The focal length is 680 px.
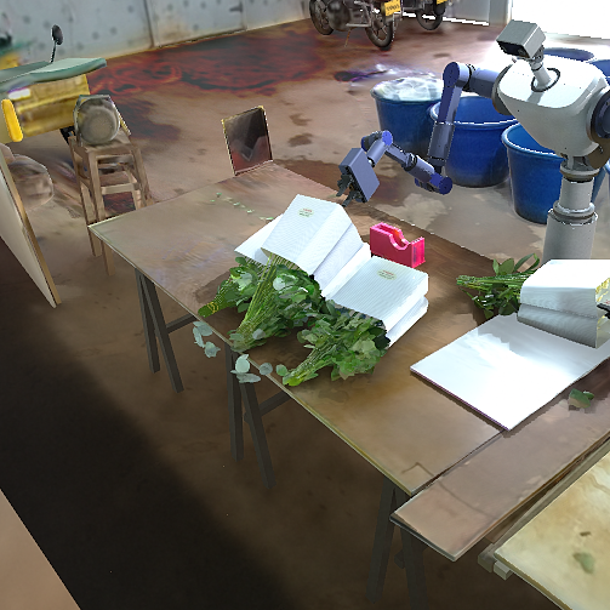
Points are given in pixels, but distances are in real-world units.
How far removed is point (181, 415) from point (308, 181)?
1.139 m

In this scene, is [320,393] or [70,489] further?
[70,489]

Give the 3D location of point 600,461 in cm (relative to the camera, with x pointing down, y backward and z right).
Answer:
(34.0, -147.7, 64.2)

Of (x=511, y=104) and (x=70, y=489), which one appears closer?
(x=511, y=104)

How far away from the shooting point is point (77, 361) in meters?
3.214

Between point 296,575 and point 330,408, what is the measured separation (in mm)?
786

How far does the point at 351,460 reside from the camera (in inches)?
101.98

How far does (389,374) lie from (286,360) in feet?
0.939

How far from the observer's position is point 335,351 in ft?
5.840

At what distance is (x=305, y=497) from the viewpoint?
244.8 cm

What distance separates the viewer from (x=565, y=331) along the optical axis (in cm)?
178.9

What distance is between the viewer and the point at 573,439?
1548 mm

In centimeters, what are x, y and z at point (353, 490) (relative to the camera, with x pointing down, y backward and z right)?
(67.1, -246.3, 17.6)

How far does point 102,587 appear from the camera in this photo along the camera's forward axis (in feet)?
7.163

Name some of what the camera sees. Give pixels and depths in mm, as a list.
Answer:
- pink tape dispenser (380, 235): 2298 mm

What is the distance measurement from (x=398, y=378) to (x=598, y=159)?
1.063 metres

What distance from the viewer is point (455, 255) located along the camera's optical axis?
7.579ft

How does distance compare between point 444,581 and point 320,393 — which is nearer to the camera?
point 320,393
